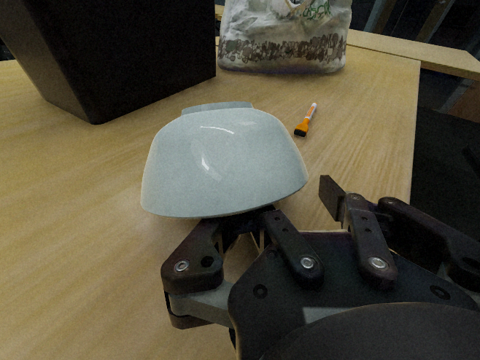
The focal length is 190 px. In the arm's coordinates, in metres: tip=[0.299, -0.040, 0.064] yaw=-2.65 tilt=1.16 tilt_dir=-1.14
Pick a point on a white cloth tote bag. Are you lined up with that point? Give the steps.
White cloth tote bag: pixel (297, 20)
Going straight down, the gripper lands at: (284, 205)
Offset right in the image ≈ 0.046 m
Offset up in the image ≈ 0.375 m
Image right, in the arm's axes = (cos(yaw), sin(yaw)) = (cos(-2.65), sin(-2.65)) = (-0.882, -0.472)
Image up, in the arm's axes = (-sin(yaw), cos(yaw)) = (0.472, -0.882)
Move = offset right × image right + offset up × image up = 0.046 × (-0.882, -0.472) + 0.375 × (0.472, -0.882) = (0.136, -0.352) m
Target = tip + move = (0.299, -0.040) + (0.136, -0.352) = (0.435, -0.392) m
Distance to move = √(0.136² + (-0.352)²) = 0.377 m
Lined up (within 0.02 m)? 0.377 ≥ 0.02, so no
